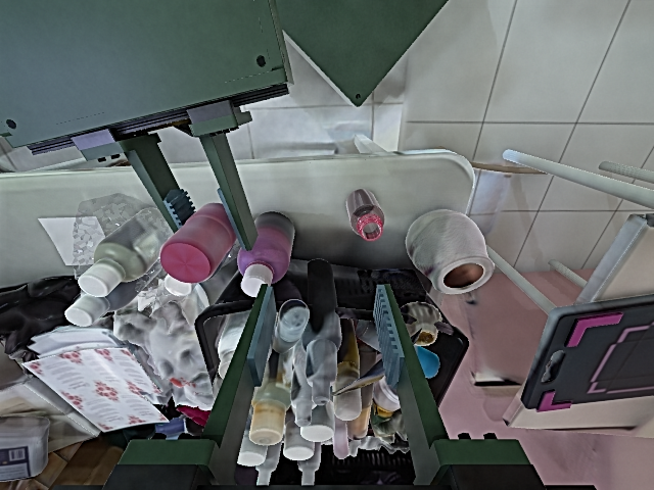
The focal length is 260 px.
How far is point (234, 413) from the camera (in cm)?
9.5
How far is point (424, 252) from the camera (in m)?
0.317
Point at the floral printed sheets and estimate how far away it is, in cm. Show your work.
Location: (102, 373)
Edges: (55, 329), (167, 422)
Apparent size = √((167 − 55)² + (422 − 329)²) = 146 px
Actual size ≈ 25.4 cm
Distance = focal length × actual size / apparent size = 260 × 25.4 / 146 = 45.2 cm
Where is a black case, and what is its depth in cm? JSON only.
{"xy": [585, 335], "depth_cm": 39.7}
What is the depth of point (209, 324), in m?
0.299
